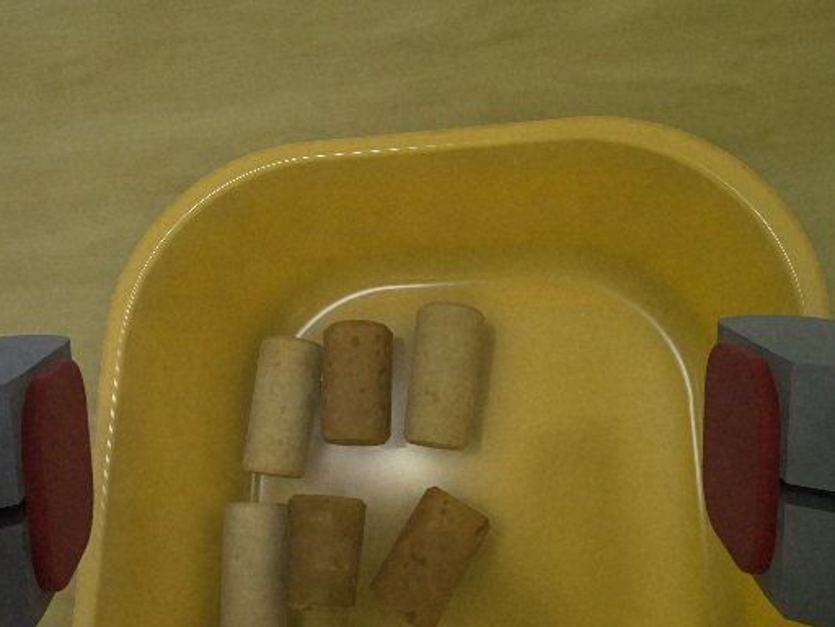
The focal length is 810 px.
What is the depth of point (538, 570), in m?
0.226
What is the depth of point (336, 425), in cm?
22.8
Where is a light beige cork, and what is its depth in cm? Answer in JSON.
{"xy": [447, 413], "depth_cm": 22.5}
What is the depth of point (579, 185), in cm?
21.0
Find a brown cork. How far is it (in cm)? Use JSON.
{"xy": [364, 404], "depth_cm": 22.9}
